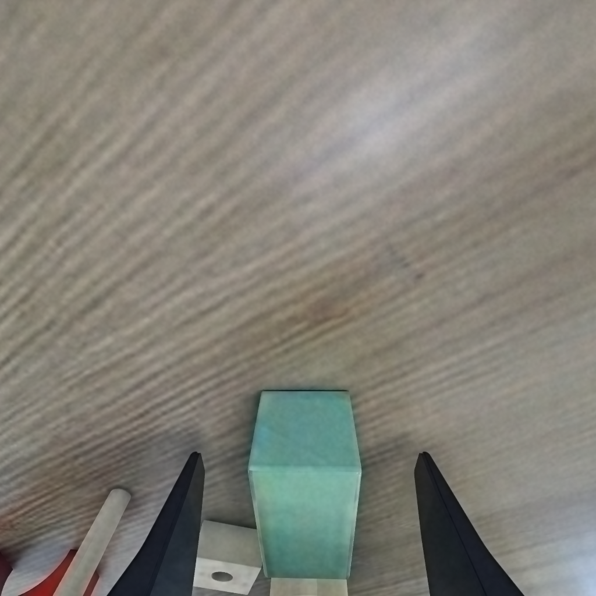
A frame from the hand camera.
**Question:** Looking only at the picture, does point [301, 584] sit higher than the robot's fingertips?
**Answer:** no

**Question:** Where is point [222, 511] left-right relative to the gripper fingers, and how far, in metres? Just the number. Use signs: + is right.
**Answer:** -0.04

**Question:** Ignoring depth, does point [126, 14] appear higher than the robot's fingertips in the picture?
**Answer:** yes

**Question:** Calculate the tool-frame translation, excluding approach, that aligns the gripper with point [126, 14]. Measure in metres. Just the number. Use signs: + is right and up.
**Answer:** [-0.04, 0.12]

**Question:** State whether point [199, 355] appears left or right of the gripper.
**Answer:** left

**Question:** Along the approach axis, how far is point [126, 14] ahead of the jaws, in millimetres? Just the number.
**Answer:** 12

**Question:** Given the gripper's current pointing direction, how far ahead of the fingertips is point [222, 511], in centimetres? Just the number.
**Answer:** 1

